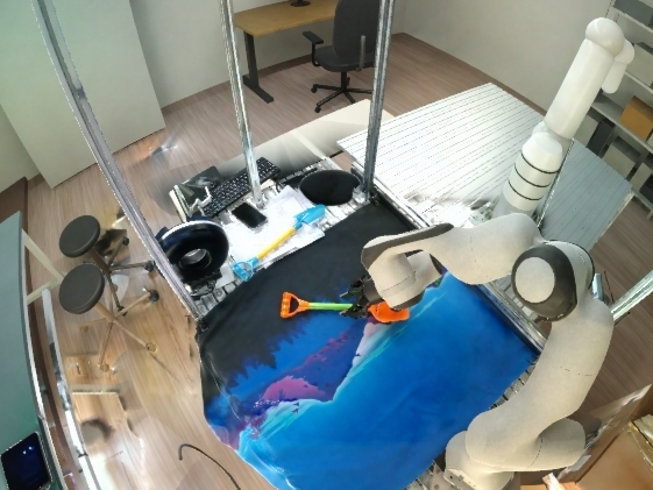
The black smartphone near x=254, y=218 is at a depth of 4.3ft.
From the viewpoint, the blue-yellow shovel near x=314, y=213 is farther than the orange-green shovel near x=318, y=305 by approximately 0.7ft.
Behind the surface at x=370, y=119, at a greater camera distance, sits the loose printed sheet near x=275, y=203, by 0.9ft.
The scene depth at the surface at x=198, y=194 is 4.7ft.
